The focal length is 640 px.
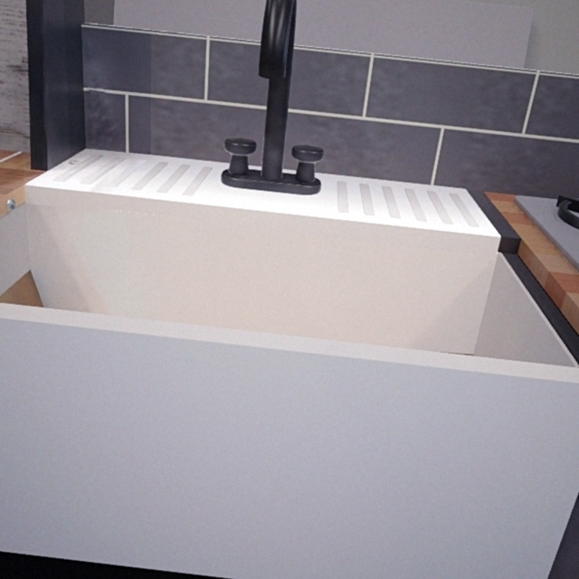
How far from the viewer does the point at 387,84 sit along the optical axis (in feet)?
1.64

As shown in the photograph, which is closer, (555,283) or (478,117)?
(555,283)

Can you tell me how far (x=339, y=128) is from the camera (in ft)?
1.69

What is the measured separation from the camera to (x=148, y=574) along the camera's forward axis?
54.6cm

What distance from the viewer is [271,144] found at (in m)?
0.46

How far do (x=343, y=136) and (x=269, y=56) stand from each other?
16.8cm

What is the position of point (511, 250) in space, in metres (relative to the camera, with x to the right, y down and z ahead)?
(0.148, -0.026, 0.425)

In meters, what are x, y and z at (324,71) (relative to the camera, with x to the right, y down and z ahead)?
(0.027, -0.171, 0.500)

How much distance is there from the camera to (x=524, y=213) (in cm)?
47.5

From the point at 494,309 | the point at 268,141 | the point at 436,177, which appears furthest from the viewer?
the point at 436,177

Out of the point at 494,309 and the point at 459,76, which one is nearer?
the point at 494,309

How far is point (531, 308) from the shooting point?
1.162ft

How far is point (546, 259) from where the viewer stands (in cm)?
38.8

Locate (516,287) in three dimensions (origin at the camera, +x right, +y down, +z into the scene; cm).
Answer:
(13.6, -0.1, 38.3)

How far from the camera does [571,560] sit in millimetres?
340

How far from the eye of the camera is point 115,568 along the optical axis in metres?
0.55

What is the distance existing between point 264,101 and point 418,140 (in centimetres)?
12.8

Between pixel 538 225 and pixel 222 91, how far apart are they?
0.26m

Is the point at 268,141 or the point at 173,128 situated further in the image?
the point at 173,128

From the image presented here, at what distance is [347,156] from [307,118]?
1.79 inches

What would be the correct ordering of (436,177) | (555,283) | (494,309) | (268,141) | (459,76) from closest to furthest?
(555,283), (494,309), (268,141), (459,76), (436,177)

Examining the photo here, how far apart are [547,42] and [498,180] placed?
64.6cm

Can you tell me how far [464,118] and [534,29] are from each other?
64.6cm
